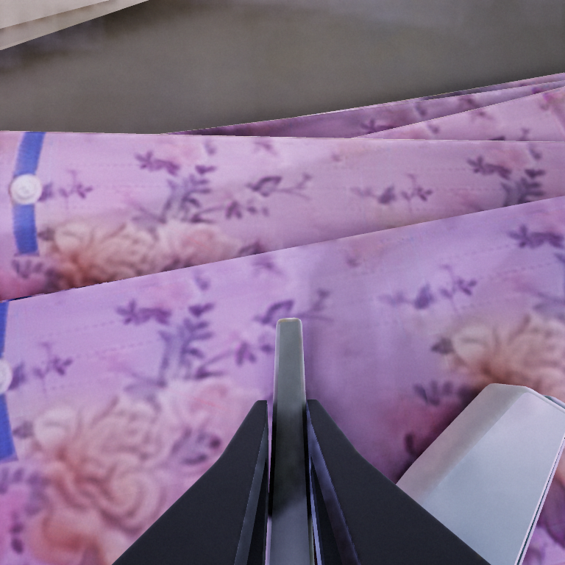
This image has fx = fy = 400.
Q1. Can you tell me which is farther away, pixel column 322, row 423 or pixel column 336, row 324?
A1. pixel column 336, row 324

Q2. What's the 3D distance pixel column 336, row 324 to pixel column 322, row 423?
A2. 0.050 m

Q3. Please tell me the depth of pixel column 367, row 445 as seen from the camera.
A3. 0.130 m

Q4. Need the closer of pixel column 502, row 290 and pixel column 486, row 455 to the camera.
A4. pixel column 486, row 455

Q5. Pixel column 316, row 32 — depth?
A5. 0.234 m

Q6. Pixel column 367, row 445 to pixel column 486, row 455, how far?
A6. 0.037 m

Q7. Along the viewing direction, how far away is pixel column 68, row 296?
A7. 0.142 m

